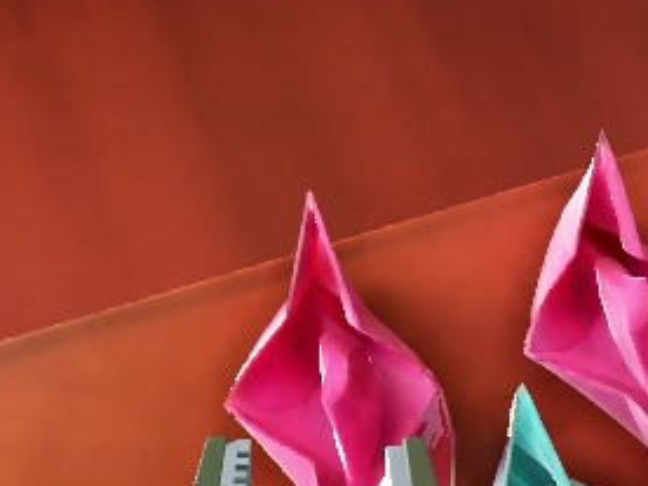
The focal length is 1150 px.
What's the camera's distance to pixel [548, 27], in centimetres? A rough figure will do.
111 cm from the camera.

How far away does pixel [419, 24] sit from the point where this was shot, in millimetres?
Somewhere near 1099 mm.

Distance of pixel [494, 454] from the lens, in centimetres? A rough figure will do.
Maybe 25 cm.

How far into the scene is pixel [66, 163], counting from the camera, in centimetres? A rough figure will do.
104 cm or so.

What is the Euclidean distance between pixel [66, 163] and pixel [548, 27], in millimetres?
Just about 474 mm.

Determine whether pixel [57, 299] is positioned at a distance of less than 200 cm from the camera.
yes

